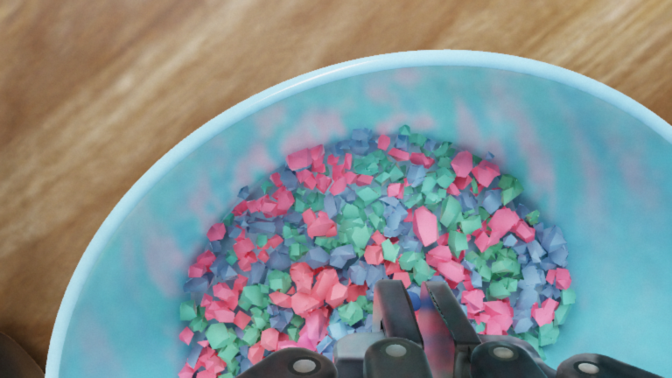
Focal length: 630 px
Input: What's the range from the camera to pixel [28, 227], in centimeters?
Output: 20 centimeters from the camera.
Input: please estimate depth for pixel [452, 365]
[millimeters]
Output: About 134 millimeters.
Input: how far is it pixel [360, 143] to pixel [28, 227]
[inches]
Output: Roughly 4 inches in a straight line.
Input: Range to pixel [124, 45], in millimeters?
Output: About 187 millimeters from the camera.
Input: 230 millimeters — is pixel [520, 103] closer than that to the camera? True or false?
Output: True.
